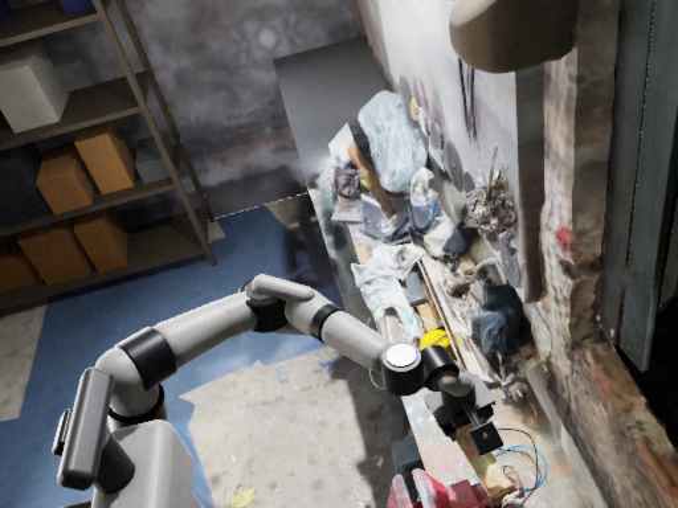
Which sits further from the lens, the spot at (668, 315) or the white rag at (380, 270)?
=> The spot at (668, 315).
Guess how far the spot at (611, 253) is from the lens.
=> 1.10 m.
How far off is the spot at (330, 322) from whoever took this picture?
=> 1.06 m.
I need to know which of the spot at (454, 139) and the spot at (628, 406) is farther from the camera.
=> The spot at (454, 139).
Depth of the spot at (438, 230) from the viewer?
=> 1.68 m.
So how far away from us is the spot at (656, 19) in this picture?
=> 0.79 m.
